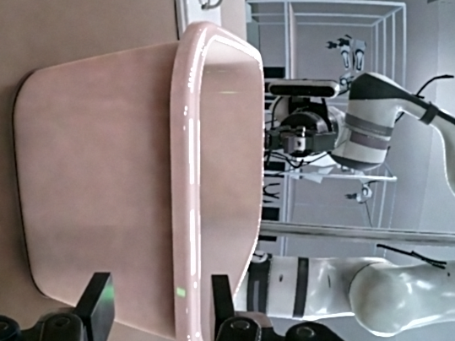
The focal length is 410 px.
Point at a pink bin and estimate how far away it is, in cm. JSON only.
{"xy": [112, 129], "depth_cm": 23.5}
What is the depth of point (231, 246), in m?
0.47
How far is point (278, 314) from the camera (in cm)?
66.2
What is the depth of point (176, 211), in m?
0.21
